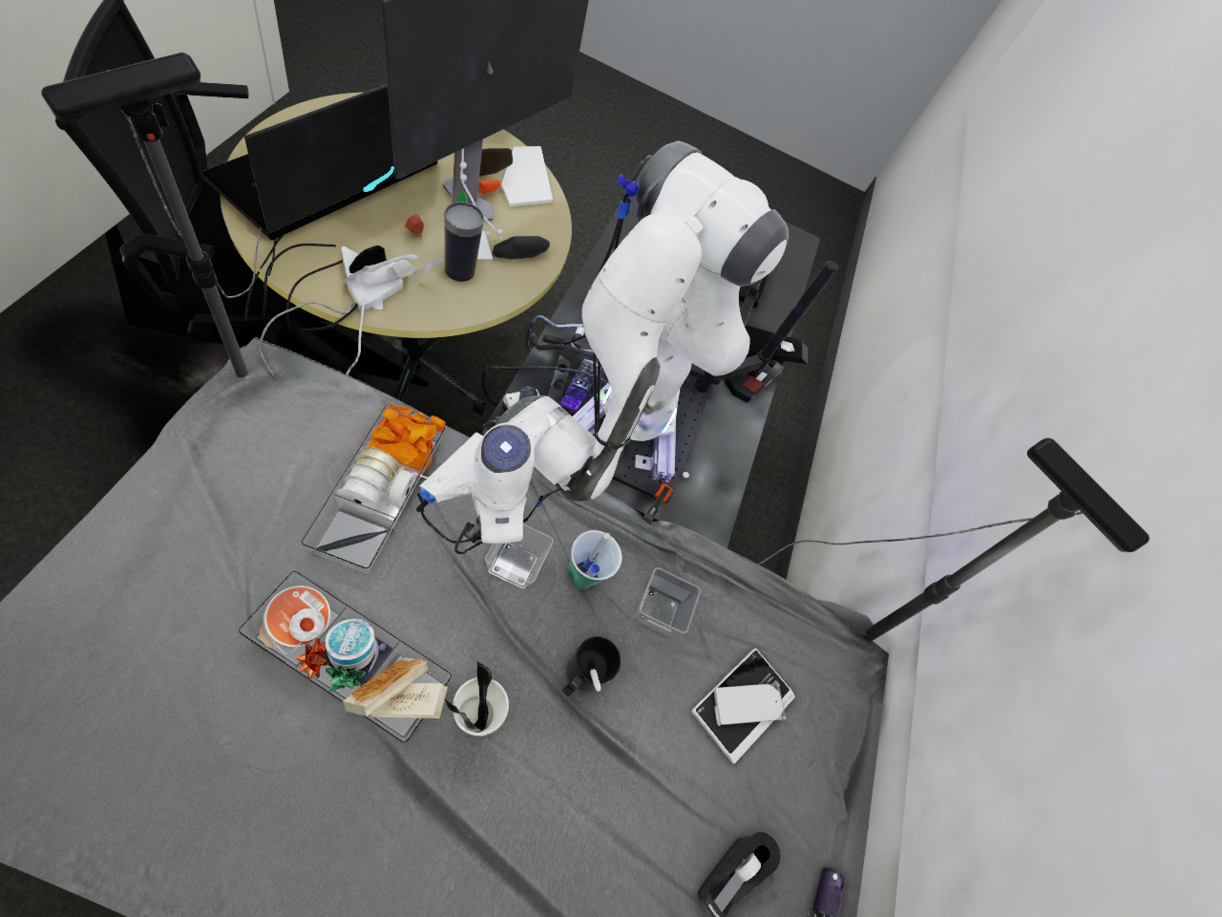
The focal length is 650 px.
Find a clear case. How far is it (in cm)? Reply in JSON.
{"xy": [652, 612], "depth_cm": 132.2}
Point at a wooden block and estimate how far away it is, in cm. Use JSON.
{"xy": [384, 685], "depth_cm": 105.4}
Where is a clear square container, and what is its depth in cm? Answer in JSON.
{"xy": [516, 570], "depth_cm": 129.0}
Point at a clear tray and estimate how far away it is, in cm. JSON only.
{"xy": [359, 557], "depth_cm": 122.6}
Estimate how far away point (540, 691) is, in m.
1.195
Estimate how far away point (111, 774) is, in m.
0.981
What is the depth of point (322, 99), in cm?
182.7
